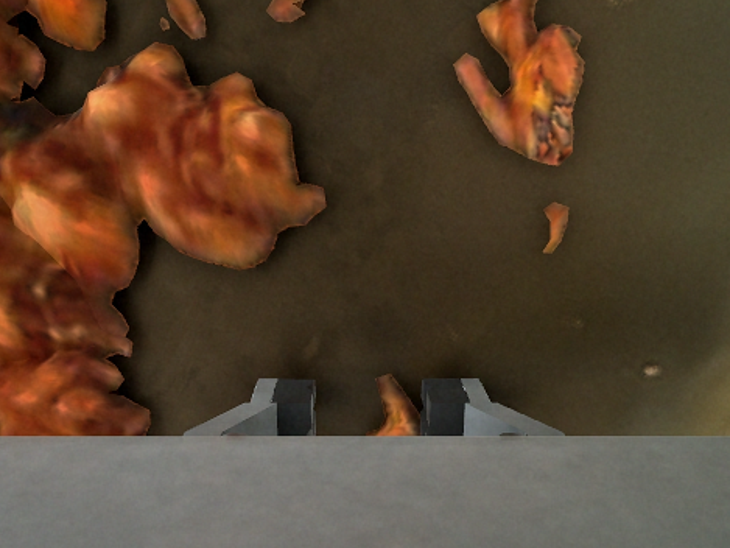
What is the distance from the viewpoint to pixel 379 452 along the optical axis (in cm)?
10.5

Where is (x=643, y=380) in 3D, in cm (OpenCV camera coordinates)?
(7.4, 2.8, 16.6)

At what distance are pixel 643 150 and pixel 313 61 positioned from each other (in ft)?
0.274

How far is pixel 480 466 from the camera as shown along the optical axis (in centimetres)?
10.1

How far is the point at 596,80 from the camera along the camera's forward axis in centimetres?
14.8

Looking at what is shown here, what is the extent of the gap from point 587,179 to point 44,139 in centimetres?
13.2

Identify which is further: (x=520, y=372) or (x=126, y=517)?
(x=520, y=372)

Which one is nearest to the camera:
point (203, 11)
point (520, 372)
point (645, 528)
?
point (645, 528)

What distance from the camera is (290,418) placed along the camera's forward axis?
145 millimetres

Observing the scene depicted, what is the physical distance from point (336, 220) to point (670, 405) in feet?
0.337

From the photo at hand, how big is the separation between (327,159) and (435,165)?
27 millimetres

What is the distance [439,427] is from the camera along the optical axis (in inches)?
5.78

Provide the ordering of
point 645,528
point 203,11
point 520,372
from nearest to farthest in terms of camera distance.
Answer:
point 645,528, point 203,11, point 520,372

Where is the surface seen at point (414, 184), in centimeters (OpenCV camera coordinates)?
(1.2, -2.3, 15.4)

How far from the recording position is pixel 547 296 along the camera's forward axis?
0.528ft

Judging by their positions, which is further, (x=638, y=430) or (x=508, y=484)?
(x=638, y=430)

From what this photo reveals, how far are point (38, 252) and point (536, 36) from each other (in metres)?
0.130

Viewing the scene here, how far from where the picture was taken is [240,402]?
0.168m

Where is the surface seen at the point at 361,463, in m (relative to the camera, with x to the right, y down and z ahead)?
(-0.001, 0.031, 0.101)

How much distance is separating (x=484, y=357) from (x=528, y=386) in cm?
1.5

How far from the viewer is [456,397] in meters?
0.148

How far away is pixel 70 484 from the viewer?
9.4 centimetres

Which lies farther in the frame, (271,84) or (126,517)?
(271,84)
